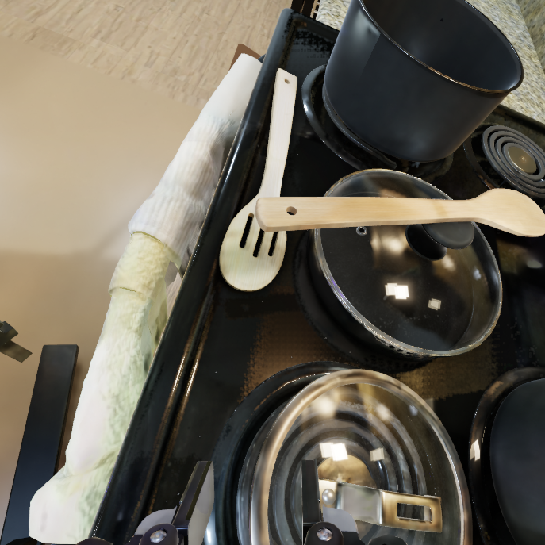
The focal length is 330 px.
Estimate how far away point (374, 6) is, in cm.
41.7
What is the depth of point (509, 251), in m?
0.423
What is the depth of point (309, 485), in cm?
13.3
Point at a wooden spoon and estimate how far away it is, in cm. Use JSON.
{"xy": [523, 213], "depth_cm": 31.2}
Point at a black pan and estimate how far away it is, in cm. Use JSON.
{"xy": [420, 64], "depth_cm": 31.0}
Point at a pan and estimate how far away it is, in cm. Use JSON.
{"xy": [441, 287], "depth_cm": 29.1}
